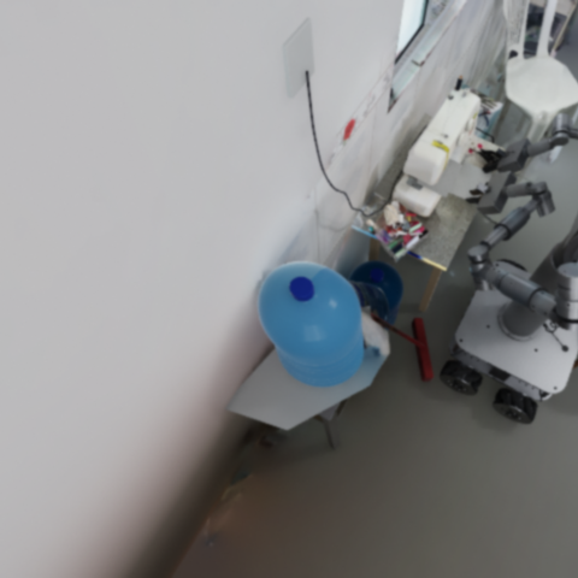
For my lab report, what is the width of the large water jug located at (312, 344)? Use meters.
0.23
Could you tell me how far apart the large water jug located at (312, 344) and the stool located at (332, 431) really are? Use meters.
0.72
